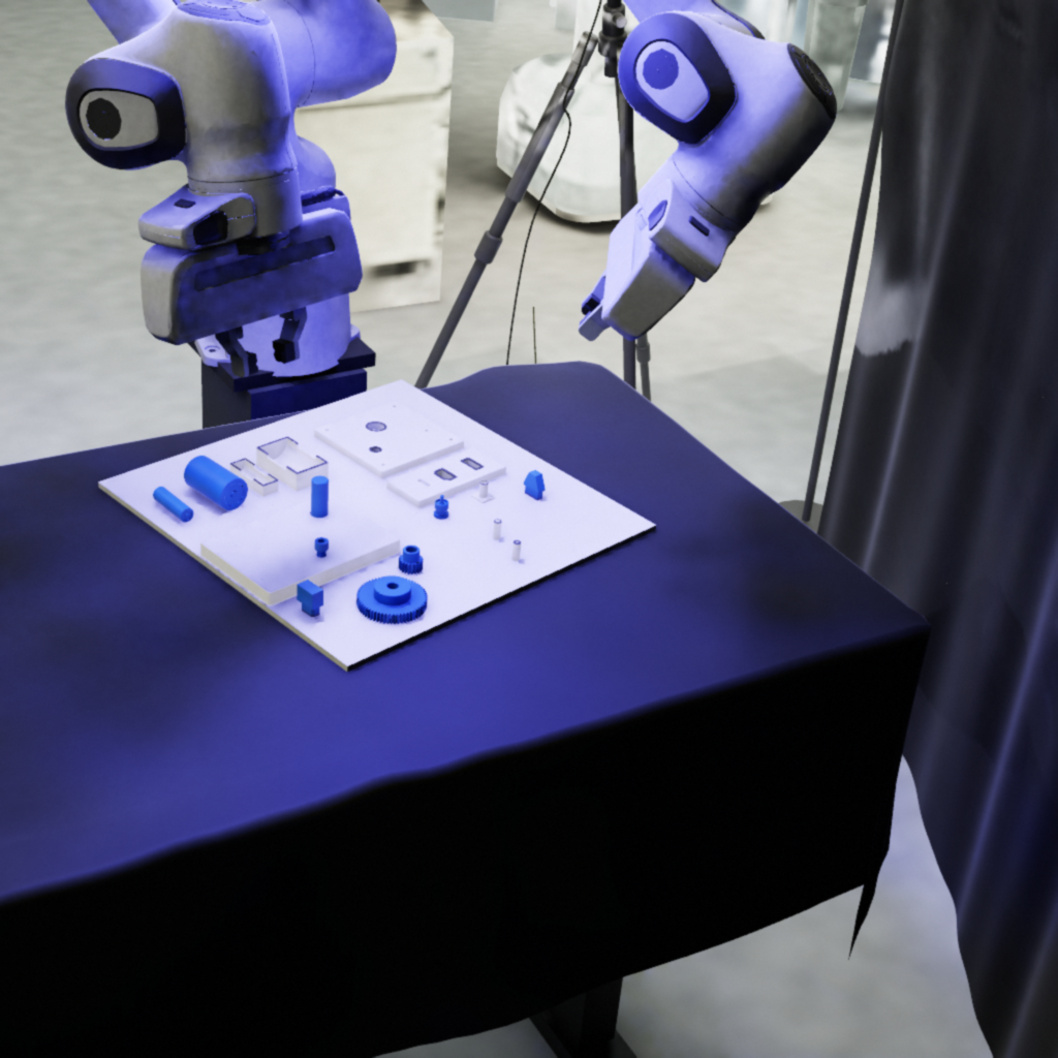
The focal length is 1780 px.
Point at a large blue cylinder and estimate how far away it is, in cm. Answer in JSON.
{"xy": [235, 490], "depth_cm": 168.2}
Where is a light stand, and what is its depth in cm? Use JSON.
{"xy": [522, 174], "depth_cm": 276.5}
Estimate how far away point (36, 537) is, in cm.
163.5
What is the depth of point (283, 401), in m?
1.942
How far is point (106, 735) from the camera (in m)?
1.398
